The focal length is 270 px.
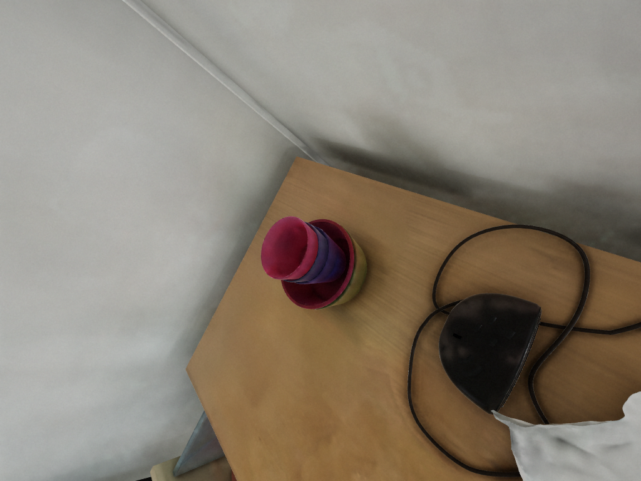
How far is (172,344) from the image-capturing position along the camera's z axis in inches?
23.75

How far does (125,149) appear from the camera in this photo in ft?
1.316

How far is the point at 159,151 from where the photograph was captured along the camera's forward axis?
0.431 m

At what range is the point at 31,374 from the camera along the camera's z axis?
44.6cm

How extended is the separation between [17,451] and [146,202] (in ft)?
1.690

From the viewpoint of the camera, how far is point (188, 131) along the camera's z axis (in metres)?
0.446

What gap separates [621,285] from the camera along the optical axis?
0.218m

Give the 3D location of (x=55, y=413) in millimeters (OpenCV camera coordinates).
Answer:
(-494, 322, 498)

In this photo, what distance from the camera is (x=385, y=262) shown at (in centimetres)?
34.7

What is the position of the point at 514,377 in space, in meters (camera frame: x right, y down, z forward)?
(0.151, 0.107, 0.208)

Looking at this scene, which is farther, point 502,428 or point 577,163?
point 502,428

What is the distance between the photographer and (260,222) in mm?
619

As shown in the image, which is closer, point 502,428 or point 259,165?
point 502,428

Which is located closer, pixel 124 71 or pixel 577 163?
pixel 577 163

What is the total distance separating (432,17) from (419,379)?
1.023ft

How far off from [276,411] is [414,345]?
0.769 ft

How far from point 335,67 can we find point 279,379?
0.404 meters

